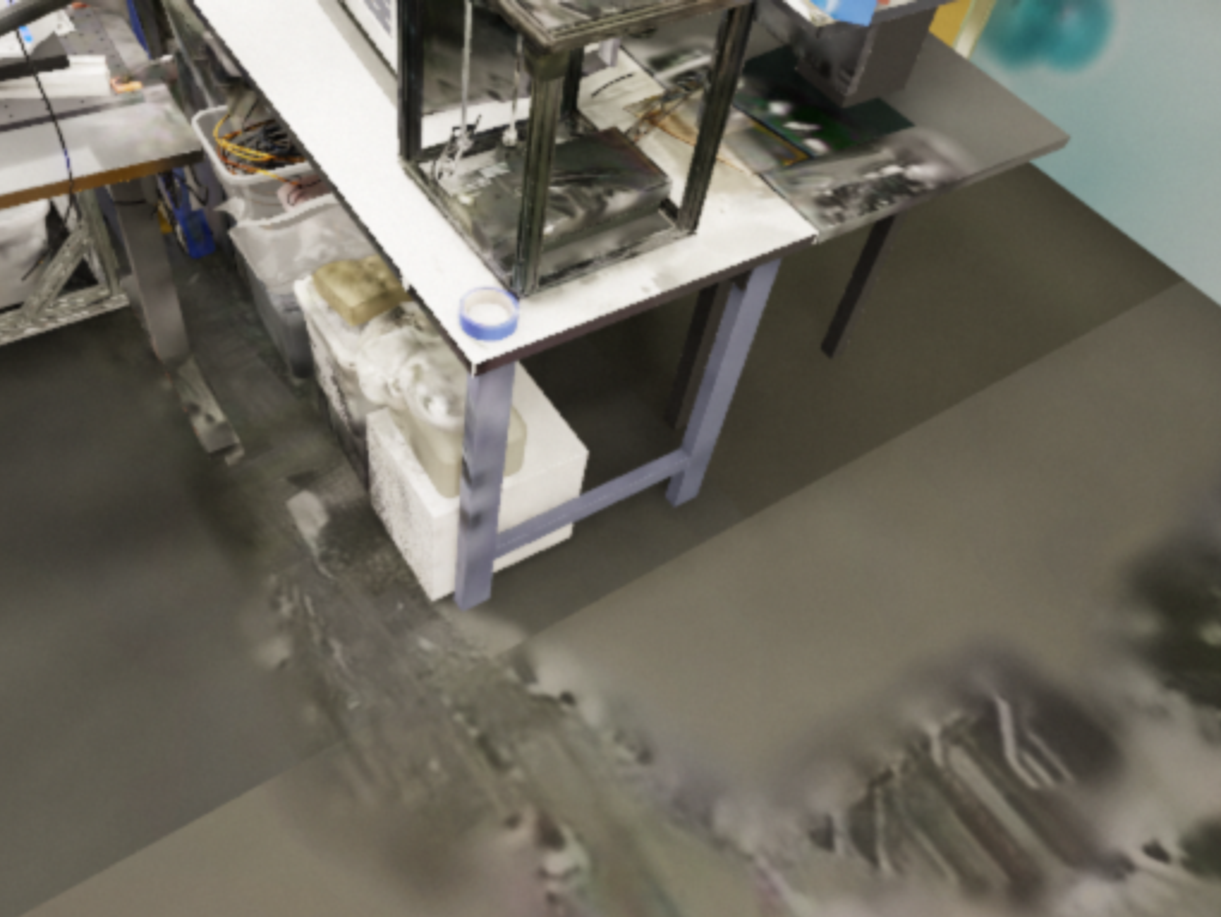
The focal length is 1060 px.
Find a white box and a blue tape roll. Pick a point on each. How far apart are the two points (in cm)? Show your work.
White box: pixel (401, 484), depth ≈ 226.3 cm
Blue tape roll: pixel (491, 293), depth ≈ 175.4 cm
Offset in the image plane ≈ 40.3 cm
Depth offset = 226.3 − 175.4 = 50.9 cm
Straight-line distance = √(offset in the image plane² + depth offset²) = √(40.3² + 50.9²) = 64.9 cm
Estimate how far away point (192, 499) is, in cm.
249.5
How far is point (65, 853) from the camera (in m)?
1.987
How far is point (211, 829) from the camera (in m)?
2.048
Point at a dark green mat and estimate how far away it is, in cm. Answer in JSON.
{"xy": [834, 130], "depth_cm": 222.0}
